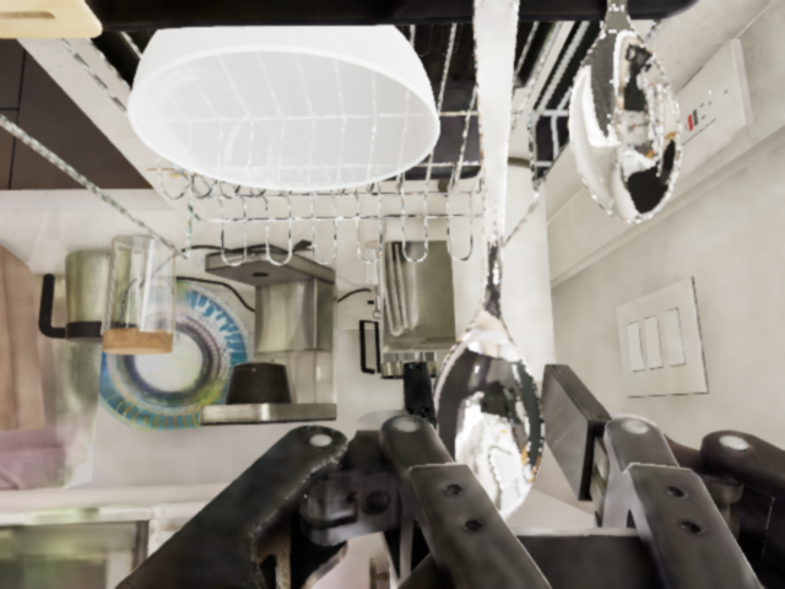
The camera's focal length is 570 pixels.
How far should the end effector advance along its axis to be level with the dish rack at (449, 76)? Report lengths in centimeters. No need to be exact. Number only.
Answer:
32
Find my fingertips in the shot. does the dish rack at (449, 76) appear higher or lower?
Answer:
higher
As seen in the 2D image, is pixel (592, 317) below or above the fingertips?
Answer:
above
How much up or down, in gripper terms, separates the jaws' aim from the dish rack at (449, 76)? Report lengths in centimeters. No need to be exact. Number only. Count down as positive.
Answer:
-12
